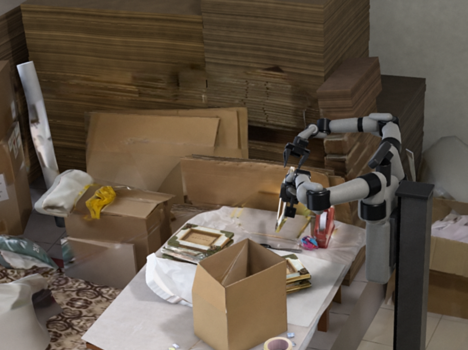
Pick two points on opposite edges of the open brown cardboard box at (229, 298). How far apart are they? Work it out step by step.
Physical size ≈ 35.5 cm
Endpoints: (192, 299), (286, 298)
Apparent size = sqrt((286 - 192)^2 + (299 - 298)^2) = 94 px
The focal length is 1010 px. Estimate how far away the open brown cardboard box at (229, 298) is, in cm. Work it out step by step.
Distance from the camera = focal length * physical size / apparent size = 1010 * 35.5 / 94 = 381.4 cm
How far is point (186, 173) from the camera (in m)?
4.805
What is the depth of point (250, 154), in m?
5.386
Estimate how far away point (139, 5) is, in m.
5.425
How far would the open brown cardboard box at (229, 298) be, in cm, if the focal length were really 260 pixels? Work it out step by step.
Distance from the camera = focal length * physical size / apparent size = 260 * 35.5 / 94 = 98.2 cm
